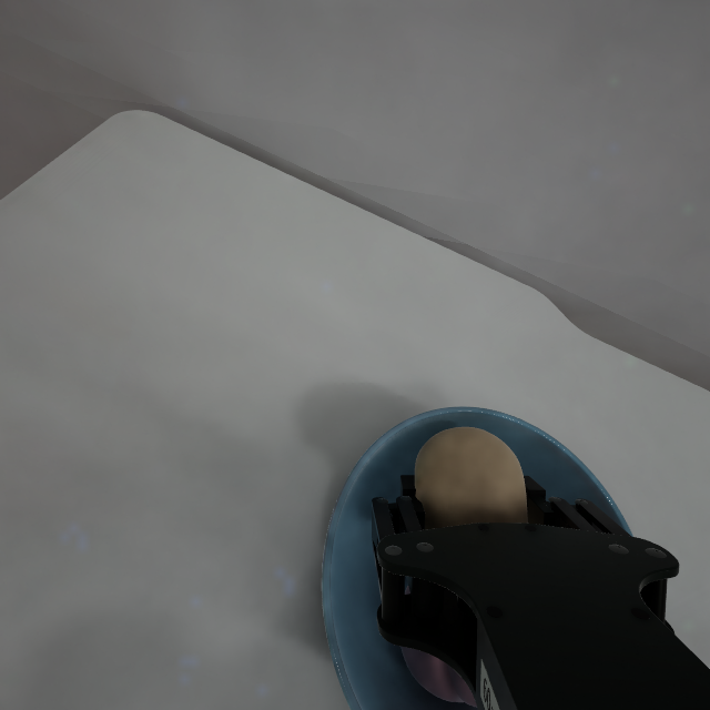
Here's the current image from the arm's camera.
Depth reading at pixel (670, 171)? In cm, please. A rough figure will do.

25 centimetres

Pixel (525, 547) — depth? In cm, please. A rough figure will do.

13 centimetres

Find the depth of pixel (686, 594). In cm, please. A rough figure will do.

26 centimetres

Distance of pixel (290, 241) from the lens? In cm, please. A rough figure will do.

32 centimetres

